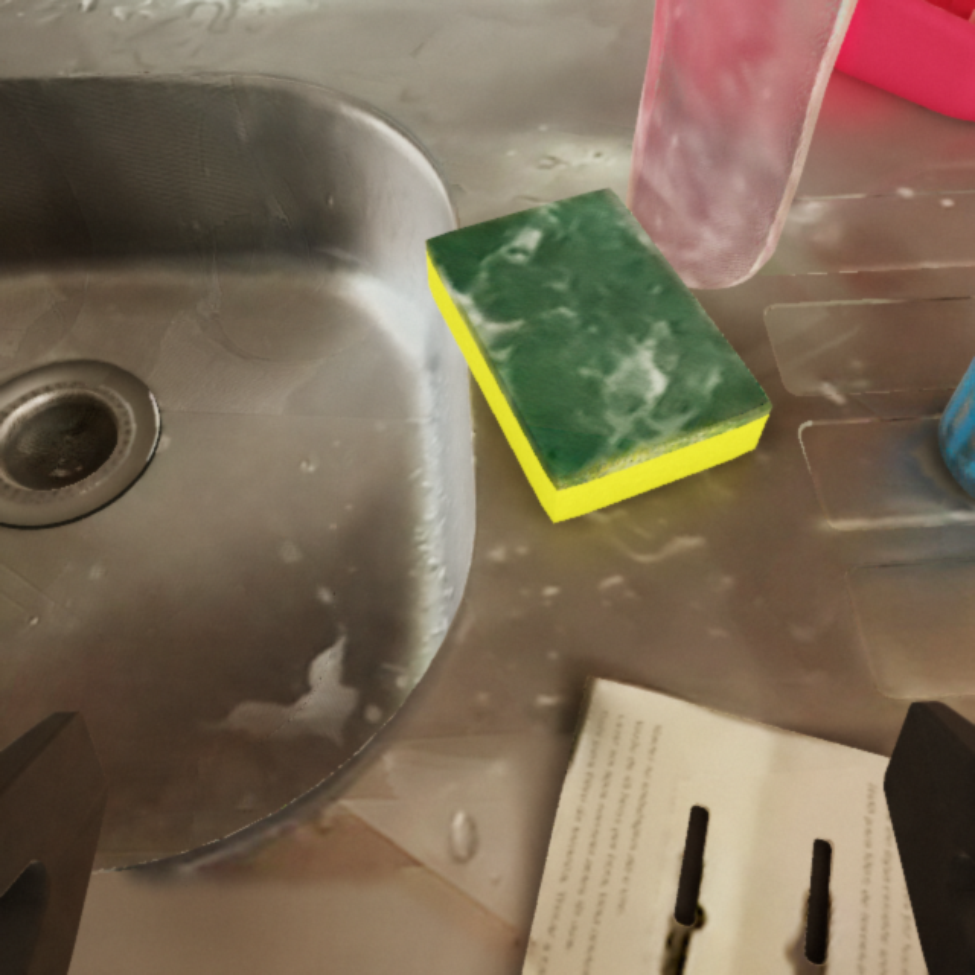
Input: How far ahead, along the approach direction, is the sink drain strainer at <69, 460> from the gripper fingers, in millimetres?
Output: roughly 308 mm
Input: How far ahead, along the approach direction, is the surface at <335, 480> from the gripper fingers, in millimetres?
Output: roughly 279 mm
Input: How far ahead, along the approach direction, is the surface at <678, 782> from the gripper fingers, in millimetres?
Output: roughly 90 mm
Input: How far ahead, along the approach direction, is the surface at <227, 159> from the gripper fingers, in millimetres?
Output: roughly 402 mm
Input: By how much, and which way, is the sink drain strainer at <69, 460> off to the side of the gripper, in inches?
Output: left by 7.9 in
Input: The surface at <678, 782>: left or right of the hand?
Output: right
